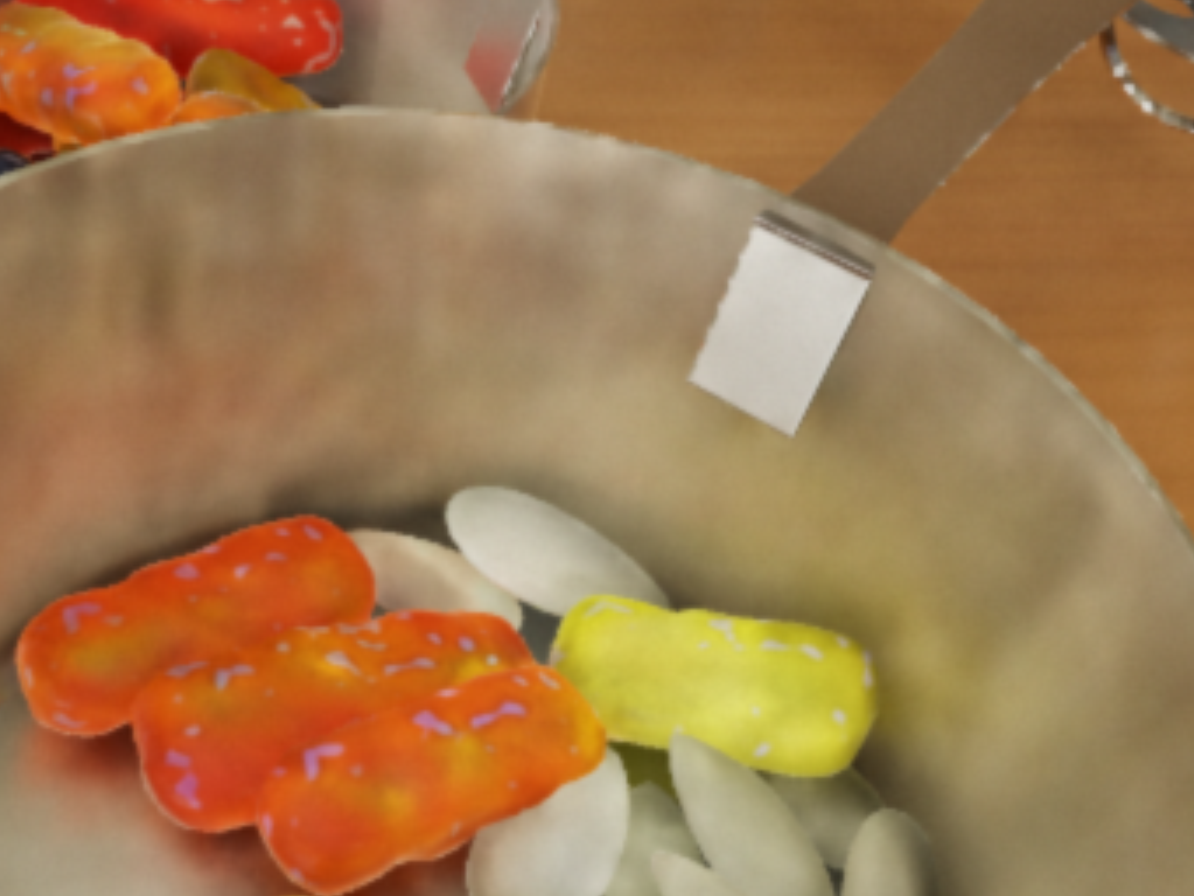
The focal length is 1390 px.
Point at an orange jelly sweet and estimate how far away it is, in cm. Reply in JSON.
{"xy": [222, 740], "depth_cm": 10.3}
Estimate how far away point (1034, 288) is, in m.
0.16
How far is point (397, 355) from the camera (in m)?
0.11
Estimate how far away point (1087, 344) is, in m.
0.16
